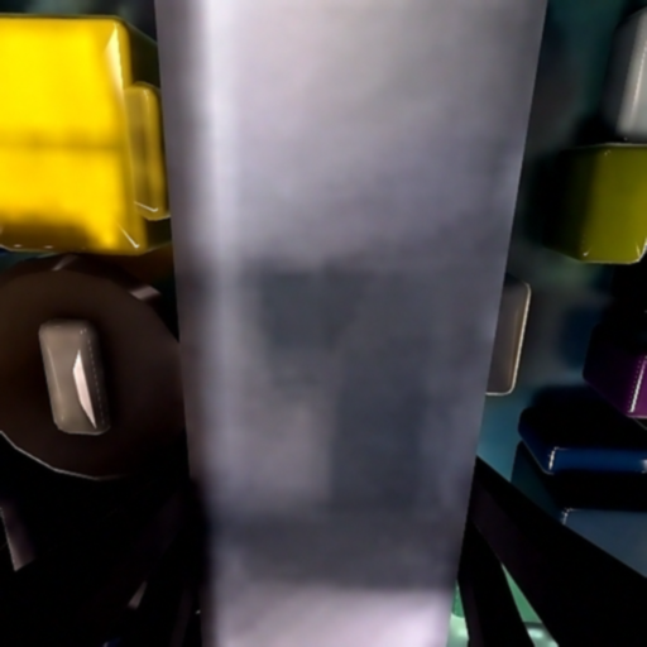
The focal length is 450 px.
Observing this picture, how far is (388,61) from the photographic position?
6.7 centimetres

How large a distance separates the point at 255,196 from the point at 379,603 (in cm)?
8.9

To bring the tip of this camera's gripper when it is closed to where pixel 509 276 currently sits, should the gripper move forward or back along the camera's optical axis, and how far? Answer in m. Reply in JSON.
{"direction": "forward", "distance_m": 0.020}

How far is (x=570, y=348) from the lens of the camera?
5.77 inches

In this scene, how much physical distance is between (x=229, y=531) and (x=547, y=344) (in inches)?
4.40

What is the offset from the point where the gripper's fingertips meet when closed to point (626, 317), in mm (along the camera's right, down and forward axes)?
(94, -36, 32)

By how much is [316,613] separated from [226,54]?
4.36 inches

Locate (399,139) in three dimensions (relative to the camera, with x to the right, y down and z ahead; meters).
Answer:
(0.012, -0.028, 0.070)

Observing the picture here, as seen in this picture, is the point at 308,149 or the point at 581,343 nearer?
the point at 308,149

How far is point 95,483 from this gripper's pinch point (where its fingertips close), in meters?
0.061

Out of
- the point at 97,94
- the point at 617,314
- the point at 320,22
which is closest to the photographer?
the point at 320,22

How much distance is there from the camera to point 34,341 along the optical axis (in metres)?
0.103

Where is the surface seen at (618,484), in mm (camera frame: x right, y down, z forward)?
(88, 48, 135)

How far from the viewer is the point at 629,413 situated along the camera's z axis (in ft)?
0.416

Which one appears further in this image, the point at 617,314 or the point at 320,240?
the point at 617,314

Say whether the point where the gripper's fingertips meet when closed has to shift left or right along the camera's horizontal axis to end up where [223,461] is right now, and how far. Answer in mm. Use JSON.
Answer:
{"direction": "left", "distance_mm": 21}

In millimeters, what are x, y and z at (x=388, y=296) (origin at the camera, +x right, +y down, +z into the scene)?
(11, -5, 78)

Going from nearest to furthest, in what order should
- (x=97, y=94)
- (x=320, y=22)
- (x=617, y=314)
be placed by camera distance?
1. (x=320, y=22)
2. (x=97, y=94)
3. (x=617, y=314)

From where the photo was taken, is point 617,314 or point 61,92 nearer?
point 61,92

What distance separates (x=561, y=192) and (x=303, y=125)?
0.088 m

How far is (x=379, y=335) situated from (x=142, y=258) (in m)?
0.063

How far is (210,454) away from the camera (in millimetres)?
90

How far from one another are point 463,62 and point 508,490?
0.234 feet

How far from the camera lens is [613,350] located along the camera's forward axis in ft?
0.435

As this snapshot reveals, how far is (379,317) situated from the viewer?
0.079 m

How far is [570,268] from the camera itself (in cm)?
13.9

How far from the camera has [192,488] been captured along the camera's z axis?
0.303 ft
